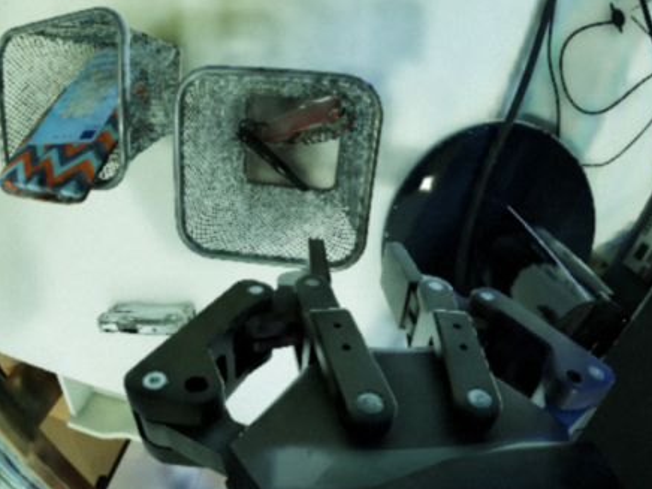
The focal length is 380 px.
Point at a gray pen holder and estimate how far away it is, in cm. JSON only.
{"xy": [266, 99], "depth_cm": 26.0}
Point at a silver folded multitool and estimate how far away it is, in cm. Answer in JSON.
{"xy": [156, 314], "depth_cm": 32.6}
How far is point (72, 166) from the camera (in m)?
0.18
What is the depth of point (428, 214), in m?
0.27
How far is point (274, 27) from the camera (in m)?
0.24
